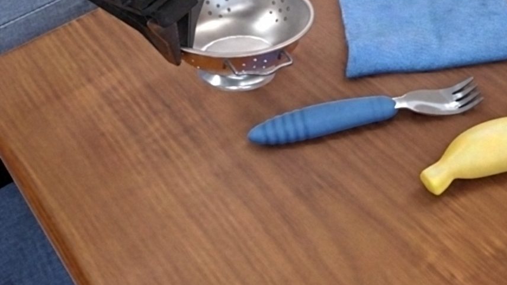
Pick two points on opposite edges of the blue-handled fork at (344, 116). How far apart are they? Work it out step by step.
Actual size ~ 14.2 cm
Edge pixels: (248, 134), (480, 92)
Apparent size = sqrt((480 - 248)**2 + (134 - 92)**2) = 236 px
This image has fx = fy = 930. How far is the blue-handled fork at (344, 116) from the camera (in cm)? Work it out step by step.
Distance = focal length * actual size / apparent size = 930 * 14.2 / 236 = 56.0 cm
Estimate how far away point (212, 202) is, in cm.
52.9
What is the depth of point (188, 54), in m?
0.530
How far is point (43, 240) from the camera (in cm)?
75.3
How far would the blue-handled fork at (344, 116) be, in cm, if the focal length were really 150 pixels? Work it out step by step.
Distance = focal length * actual size / apparent size = 150 * 14.2 / 236 = 9.0 cm
